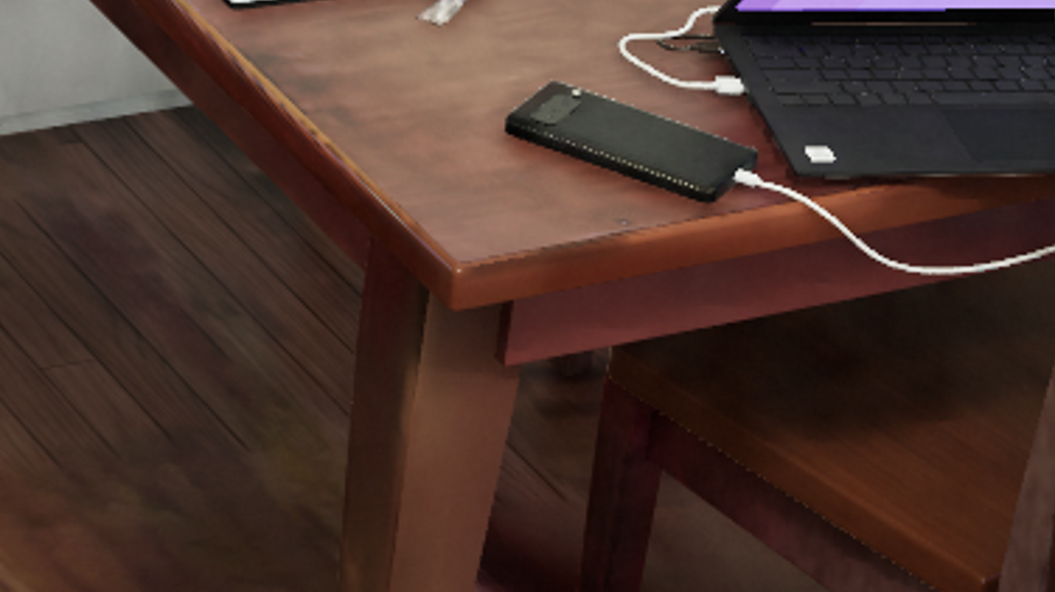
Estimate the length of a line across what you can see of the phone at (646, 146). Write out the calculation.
Physical size ~ 16.5 cm
Edge pixels: (523, 103), (734, 178)
Apparent size = sqrt((734 - 523)**2 + (178 - 103)**2) = 224 px
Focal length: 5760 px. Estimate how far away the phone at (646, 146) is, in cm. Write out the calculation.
Distance from the camera = focal length * physical size / apparent size = 5760 * 16.5 / 224 = 424.3 cm
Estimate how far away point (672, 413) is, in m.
4.397
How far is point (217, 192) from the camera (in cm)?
550.0
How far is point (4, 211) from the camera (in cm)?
541.9
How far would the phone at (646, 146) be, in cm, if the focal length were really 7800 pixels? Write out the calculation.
Distance from the camera = focal length * physical size / apparent size = 7800 * 16.5 / 224 = 574.6 cm
